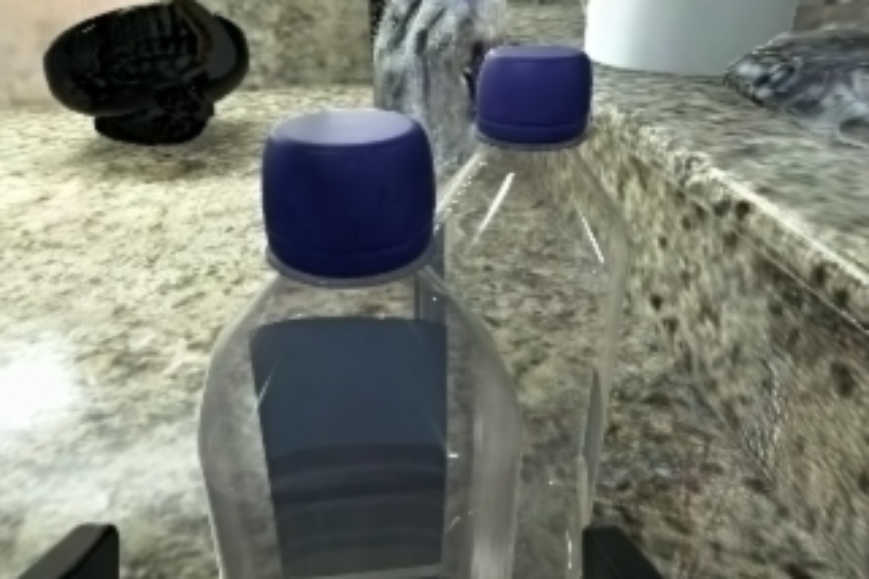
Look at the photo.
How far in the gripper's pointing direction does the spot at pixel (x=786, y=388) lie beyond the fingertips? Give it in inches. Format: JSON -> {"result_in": 4.8}
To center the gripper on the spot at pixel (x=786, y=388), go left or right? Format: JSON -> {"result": "right"}
